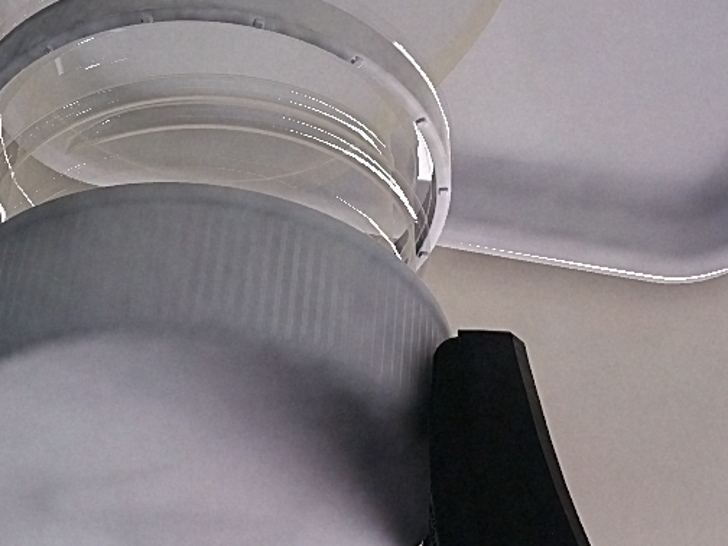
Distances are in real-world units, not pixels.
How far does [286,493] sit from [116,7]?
0.038m

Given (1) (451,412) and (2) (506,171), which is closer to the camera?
(1) (451,412)

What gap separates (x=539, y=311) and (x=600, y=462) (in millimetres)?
48

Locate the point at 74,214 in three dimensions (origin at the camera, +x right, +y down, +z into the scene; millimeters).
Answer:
(-20, -4, 108)

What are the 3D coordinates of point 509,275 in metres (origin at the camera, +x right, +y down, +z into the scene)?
(0.036, 0.001, 0.378)

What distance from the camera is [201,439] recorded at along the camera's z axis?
11.0 cm

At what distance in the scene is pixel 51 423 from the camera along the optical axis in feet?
0.357

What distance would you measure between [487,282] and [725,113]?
7.0cm

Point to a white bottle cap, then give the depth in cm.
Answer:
[132,439], 11.0 cm

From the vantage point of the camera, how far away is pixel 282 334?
0.336 feet

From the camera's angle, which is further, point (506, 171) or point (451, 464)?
point (506, 171)

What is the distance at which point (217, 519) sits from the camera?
11.8cm

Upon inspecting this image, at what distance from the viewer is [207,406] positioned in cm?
10.7

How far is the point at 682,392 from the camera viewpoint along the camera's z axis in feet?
1.308

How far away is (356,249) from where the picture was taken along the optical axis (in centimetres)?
11.0

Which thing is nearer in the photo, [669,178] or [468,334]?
[468,334]

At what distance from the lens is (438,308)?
11.7 centimetres

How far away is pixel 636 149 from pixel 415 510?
0.261m
